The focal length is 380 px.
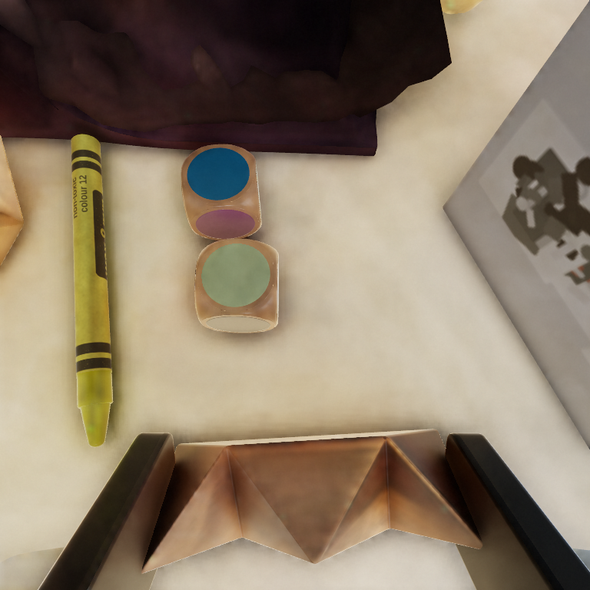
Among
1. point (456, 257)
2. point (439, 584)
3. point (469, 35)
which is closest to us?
point (439, 584)

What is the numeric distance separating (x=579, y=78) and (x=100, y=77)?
116mm

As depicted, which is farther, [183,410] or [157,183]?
[157,183]

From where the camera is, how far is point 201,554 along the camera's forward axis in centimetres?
8.9

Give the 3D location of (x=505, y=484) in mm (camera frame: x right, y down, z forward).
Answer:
(38, 34, 68)

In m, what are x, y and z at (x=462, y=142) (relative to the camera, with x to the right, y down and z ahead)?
(0.057, -0.052, 0.129)

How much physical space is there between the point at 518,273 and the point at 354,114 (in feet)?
0.225

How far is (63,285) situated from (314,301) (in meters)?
0.072

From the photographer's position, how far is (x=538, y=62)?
0.142 meters

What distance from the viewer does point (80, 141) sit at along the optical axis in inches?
4.55

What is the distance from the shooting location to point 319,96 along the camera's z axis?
0.366 ft

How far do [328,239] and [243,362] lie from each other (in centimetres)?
4.5

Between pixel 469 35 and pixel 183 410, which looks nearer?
pixel 183 410

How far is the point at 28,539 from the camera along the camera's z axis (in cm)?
8.9

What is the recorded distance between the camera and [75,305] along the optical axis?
10.0 cm

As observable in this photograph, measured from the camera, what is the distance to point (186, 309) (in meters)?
0.108

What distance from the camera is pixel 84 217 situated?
10.7cm

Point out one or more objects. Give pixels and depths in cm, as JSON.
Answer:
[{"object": "yellow crayon", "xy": [101, 399], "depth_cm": 9.3}, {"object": "brown block", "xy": [319, 478], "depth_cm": 7.2}]
